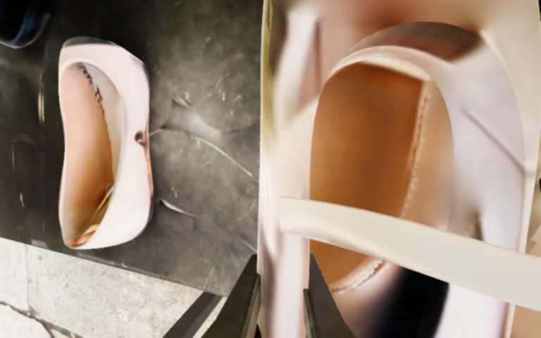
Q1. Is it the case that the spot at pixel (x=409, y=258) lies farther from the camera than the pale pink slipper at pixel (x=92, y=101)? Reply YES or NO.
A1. NO

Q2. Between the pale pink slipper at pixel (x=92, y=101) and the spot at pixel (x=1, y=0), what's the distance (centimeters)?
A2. Between the pale pink slipper at pixel (x=92, y=101) and the spot at pixel (x=1, y=0), the distance is 11.1 centimeters.

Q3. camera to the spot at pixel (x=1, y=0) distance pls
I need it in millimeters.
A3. The camera sees the spot at pixel (x=1, y=0) at a depth of 232 millimeters.

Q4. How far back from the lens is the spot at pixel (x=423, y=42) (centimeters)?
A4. In camera coordinates, the spot at pixel (x=423, y=42) has a depth of 8.8 centimeters.

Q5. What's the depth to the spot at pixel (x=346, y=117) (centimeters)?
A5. Relative to the camera, the spot at pixel (x=346, y=117) sits at a depth of 11.3 centimeters.

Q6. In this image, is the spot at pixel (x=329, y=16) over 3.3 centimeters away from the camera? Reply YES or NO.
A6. YES

